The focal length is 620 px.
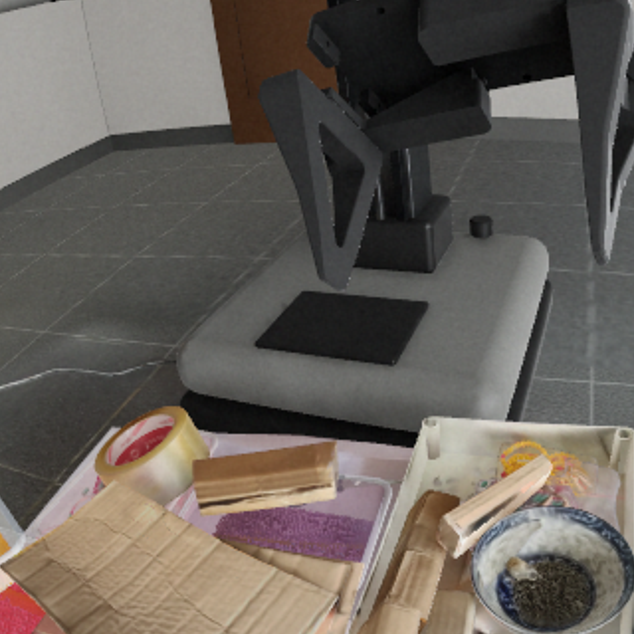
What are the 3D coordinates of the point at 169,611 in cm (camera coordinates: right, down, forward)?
(-9.4, 18.0, 35.0)

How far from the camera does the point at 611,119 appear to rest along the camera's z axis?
0.526ft

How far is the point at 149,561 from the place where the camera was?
38.6cm

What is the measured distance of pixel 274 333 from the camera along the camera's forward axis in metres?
0.84

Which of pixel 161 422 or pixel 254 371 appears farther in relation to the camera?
pixel 254 371

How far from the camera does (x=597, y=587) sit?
1.301ft

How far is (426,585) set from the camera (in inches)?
16.10

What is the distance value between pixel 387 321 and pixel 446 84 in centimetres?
59.6

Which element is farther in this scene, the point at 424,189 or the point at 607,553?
the point at 424,189

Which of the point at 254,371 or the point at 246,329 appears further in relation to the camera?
the point at 246,329

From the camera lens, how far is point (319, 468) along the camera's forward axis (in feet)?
1.61

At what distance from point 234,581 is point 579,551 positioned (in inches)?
10.20

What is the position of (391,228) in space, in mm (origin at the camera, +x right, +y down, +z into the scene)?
(111, -133, 926)

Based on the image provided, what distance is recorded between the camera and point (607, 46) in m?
0.16

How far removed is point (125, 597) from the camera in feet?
1.18

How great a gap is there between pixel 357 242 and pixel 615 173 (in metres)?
0.10

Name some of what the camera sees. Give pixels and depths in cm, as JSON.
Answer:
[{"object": "brown cardboard block", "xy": [488, 512], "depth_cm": 42.3}]

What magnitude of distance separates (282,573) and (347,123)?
266mm
